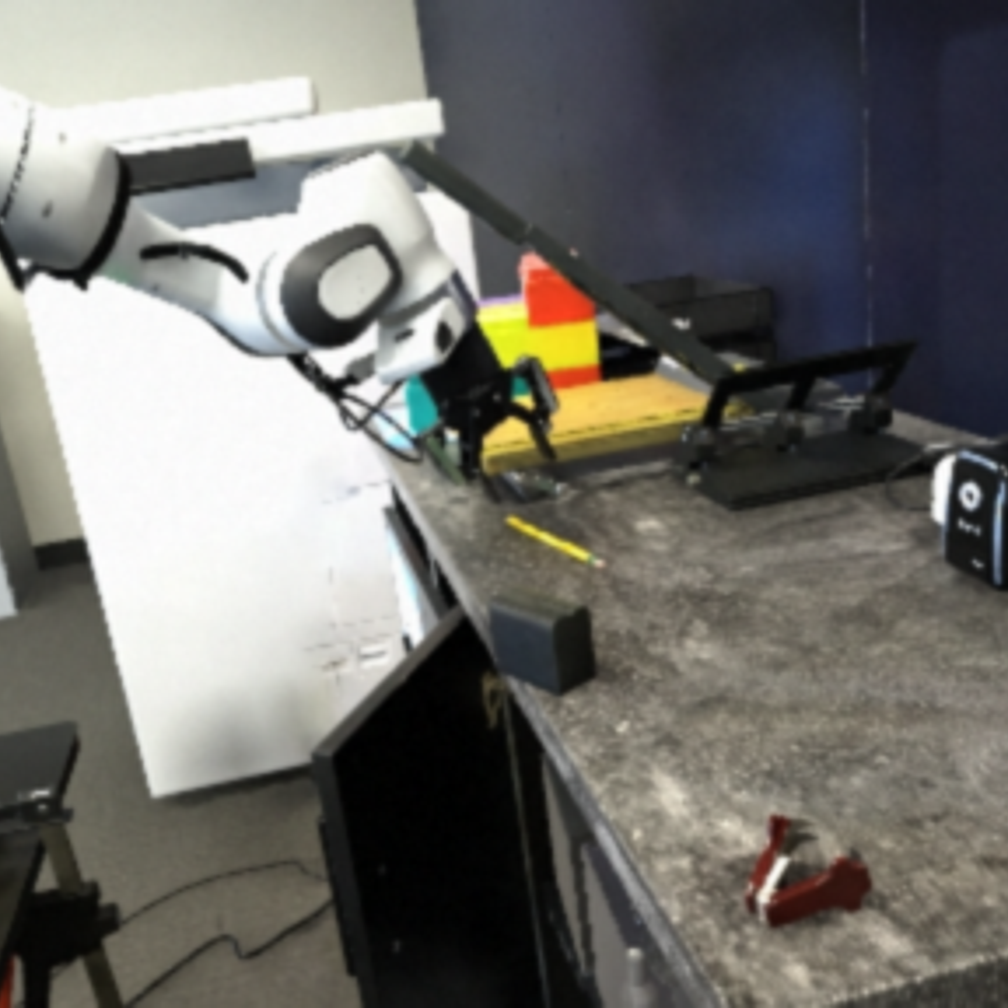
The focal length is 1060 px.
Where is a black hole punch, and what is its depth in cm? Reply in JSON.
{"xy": [743, 477], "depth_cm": 109.3}
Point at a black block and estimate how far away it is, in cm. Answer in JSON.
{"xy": [533, 628], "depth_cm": 74.2}
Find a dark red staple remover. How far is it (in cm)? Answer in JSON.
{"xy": [782, 834], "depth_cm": 52.7}
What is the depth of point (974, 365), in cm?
116.1
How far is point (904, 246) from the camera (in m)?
1.24
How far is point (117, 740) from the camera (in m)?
2.62
